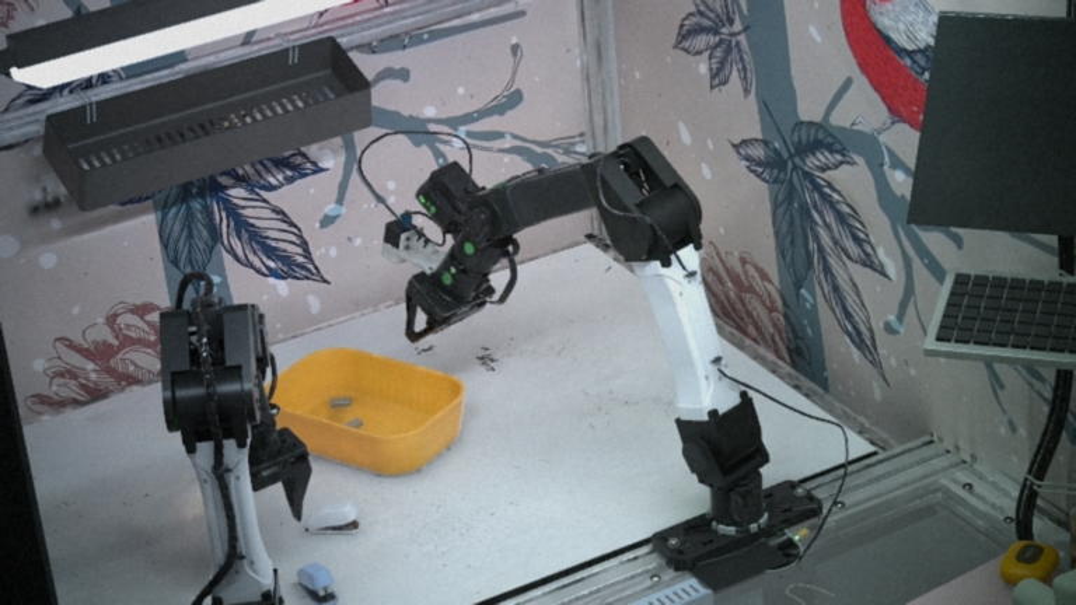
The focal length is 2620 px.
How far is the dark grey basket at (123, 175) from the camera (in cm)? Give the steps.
Real span ≈ 42.0 cm
Edge pixels: (47, 161), (358, 67)
Span in pixels = √((358 - 47)² + (161 - 67)²) = 325 px
Distance = focal length × real span / span in pixels = 2620 × 42.0 / 325 = 338.6 cm
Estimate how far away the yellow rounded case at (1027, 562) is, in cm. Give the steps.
Real span ≈ 6.4 cm
Edge pixels: (1000, 562), (1058, 562)
Span in pixels = 1058 - 1000 = 58 px
Distance = focal length × real span / span in pixels = 2620 × 6.4 / 58 = 289.1 cm
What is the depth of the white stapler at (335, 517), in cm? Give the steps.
Real span ≈ 5.6 cm
Edge pixels: (308, 517), (355, 517)
Span in pixels = 355 - 308 = 47 px
Distance = focal length × real span / span in pixels = 2620 × 5.6 / 47 = 312.2 cm
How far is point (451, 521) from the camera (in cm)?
310.6
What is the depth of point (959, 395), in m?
3.114
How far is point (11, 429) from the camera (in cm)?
196.0
